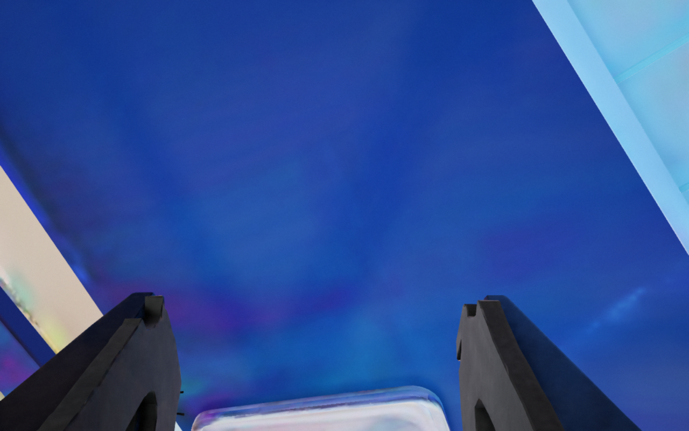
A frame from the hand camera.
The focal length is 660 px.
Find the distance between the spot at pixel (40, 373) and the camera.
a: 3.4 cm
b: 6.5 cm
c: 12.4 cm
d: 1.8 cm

b

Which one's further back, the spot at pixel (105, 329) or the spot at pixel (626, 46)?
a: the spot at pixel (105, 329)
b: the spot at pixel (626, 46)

b

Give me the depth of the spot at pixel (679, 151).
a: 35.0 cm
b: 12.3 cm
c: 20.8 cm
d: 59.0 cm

b

